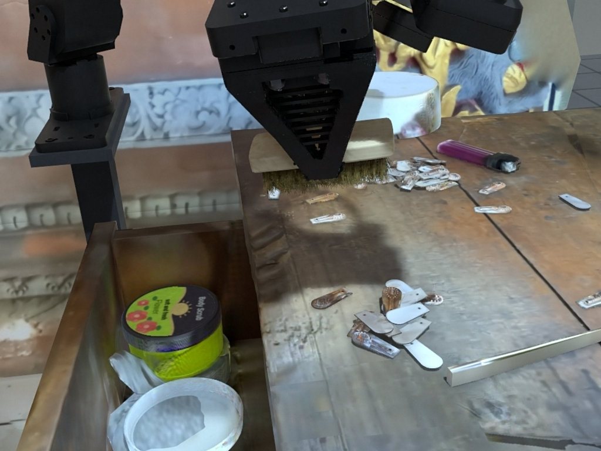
Operator: What is the true 3D distance from the spot at pixel <201, 244> to the wooden brush at <276, 171>? Report lengths in m. Answer in JSON.
Robot: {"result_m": 0.291}
Operator: please estimate depth for the spot at pixel <201, 244>
Report lengths in m. Answer in JSON.
Robot: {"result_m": 0.640}
Operator: Depth estimate for the spot at pixel <224, 225>, please. Report lengths in m. Answer in JSON.
Robot: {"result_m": 0.645}
Operator: farther from camera: the white round dish at <213, 396> than the wooden brush at <276, 171>? Answer in JSON.
Robot: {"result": true}
